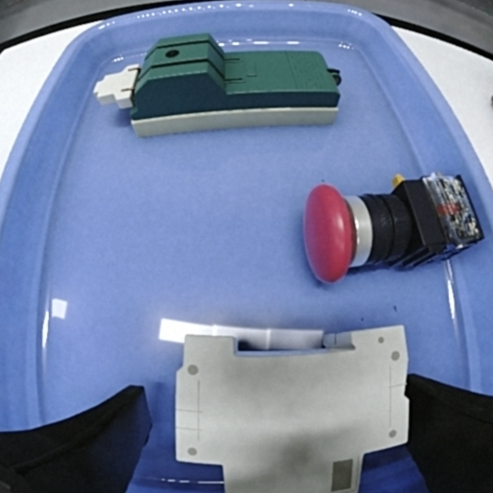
How far does the hand need to go straight ahead to be even with the green electrical component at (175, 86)? 3.6 centimeters
How would you describe where pixel (434, 102) is, relative to the fingers, on all three gripper axes? right by 9.8 centimeters, up by 13.8 centimeters and forward by 4.2 centimeters
How far is the green electrical component laterally from where the fingertips are? left by 4.8 centimeters
fingertips—pixel (372, 78) distance? 21.3 centimeters
In the hand cam, gripper up or down to aim squarely at the green electrical component? up
